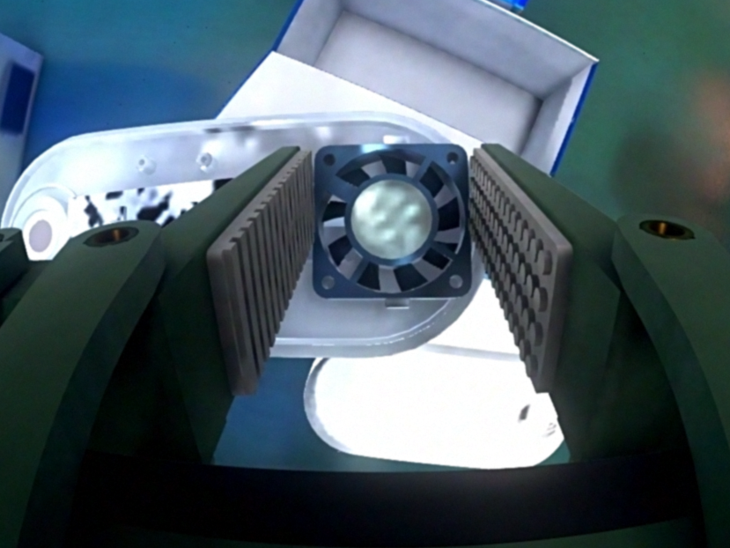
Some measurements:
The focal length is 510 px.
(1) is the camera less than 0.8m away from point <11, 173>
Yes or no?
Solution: Yes.
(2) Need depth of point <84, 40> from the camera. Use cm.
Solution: Depth: 36.7cm.
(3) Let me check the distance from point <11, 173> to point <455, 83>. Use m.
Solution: It comes to 0.377m.
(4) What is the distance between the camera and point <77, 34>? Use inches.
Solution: Maybe 14.4in.
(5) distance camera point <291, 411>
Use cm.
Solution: I'd say 38.6cm.
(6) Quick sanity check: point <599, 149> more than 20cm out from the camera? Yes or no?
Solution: Yes.
